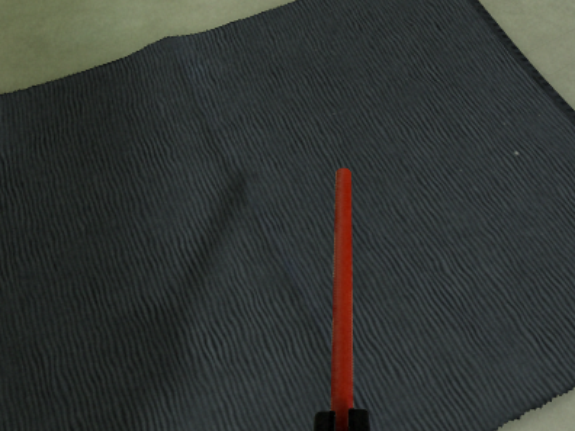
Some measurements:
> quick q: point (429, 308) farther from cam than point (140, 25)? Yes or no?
No
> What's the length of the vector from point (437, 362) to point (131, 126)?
244 millimetres
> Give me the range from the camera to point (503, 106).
372 millimetres
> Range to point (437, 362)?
290 millimetres
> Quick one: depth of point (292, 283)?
319 millimetres
